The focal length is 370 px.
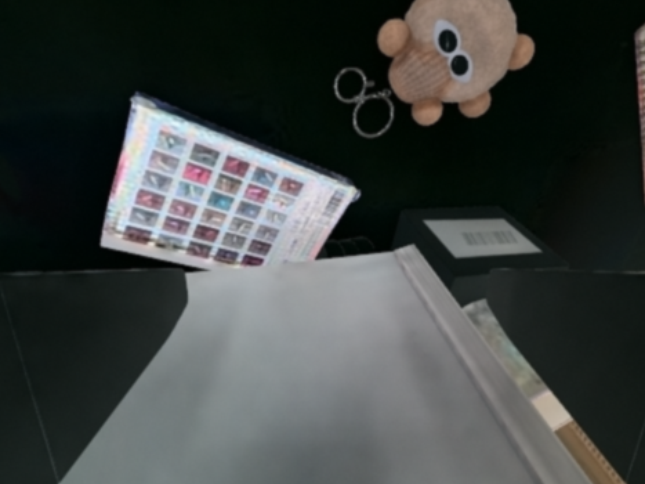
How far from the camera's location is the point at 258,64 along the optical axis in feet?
0.72

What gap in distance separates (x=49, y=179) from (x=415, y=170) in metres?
0.25

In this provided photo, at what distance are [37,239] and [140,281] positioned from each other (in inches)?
8.77

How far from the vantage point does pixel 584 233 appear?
39.8 cm

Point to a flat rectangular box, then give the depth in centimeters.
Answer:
(236, 192), 24.5 centimeters

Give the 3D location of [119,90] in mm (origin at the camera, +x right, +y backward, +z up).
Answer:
(-113, -210, 84)

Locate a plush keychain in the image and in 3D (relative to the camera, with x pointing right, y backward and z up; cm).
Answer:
(474,39), at (7.9, -19.3, 10.5)

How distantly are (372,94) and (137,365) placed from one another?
0.22 metres

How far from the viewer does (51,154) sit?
0.22 metres

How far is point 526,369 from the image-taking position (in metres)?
0.22

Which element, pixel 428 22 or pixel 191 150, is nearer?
pixel 428 22

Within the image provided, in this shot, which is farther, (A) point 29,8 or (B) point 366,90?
(B) point 366,90

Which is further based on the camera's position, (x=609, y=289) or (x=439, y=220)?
(x=439, y=220)

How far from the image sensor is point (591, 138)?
0.32m

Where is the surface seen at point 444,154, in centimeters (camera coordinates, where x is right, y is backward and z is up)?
(9.6, -29.0, 6.9)

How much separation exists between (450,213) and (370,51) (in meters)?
0.15

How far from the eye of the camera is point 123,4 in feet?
0.62

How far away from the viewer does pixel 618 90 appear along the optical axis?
29.7 cm

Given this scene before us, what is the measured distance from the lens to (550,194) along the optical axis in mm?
348
